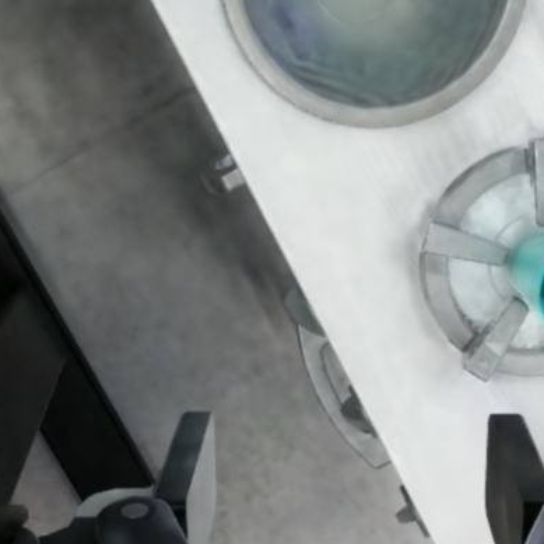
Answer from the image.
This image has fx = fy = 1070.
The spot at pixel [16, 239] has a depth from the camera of 99.7 cm.
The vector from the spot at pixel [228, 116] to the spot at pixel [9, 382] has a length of 33.1 cm.
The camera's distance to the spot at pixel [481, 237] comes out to 57.4 cm.
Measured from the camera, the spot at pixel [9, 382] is 80.2 cm away.
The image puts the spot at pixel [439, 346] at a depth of 60.6 cm.
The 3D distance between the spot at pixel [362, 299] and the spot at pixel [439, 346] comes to 5.3 cm.
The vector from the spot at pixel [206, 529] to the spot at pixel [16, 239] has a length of 83.1 cm.
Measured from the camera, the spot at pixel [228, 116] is 57.0 cm away.
